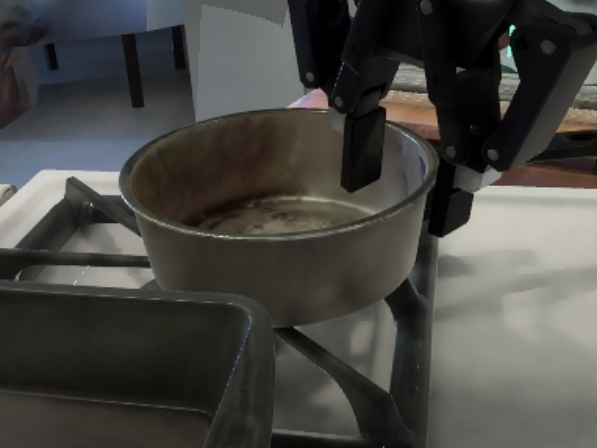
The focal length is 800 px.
Which sits closer to the camera, the point at column 358, row 263 or the point at column 74, row 261, in this frame? Reply in plain English.

That would be the point at column 358, row 263.

Depth to the point at column 241, row 130, please. No need to be exact. Reply in plain English.

Its depth is about 19 inches.

Estimate the camera's range to the point at column 403, row 292. No need to be exact. Reply in plain English.

About 16 inches.

How much farther from the viewer is the point at column 489, row 362 than the point at column 372, row 74? No need to be exact. Reply in plain English.

Just about 2 inches.

Check whether the distance from the camera to the point at column 444, row 352 is below 40 inches.

Yes

The point at column 489, row 362 and the point at column 74, row 261: distance? No need to be exact. Reply in plain English.

Somewhere around 9 inches.

